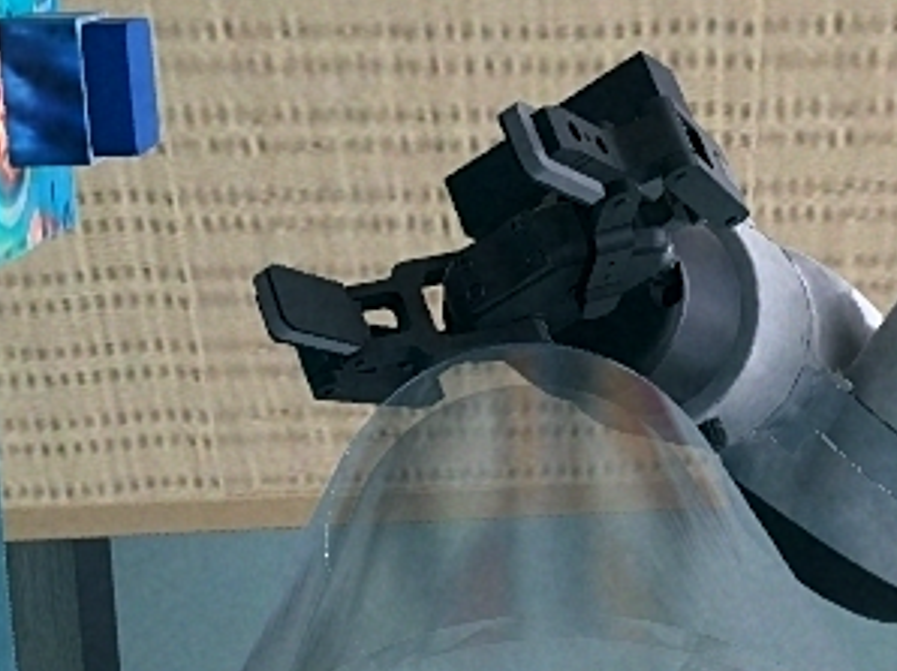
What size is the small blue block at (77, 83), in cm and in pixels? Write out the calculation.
Real span ≈ 6.4 cm
Edge pixels: (71, 12), (84, 164)
Span in pixels = √((84 − 71)² + (164 − 12)²) = 153 px
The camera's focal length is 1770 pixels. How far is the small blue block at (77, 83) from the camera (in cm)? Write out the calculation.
Distance from the camera = focal length × real span / span in pixels = 1770 × 6.4 / 153 = 74.0 cm
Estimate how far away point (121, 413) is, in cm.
127.9
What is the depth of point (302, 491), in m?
1.319
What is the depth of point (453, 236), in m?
1.208
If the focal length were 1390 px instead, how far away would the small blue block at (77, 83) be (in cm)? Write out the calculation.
Distance from the camera = focal length × real span / span in pixels = 1390 × 6.4 / 153 = 58.1 cm
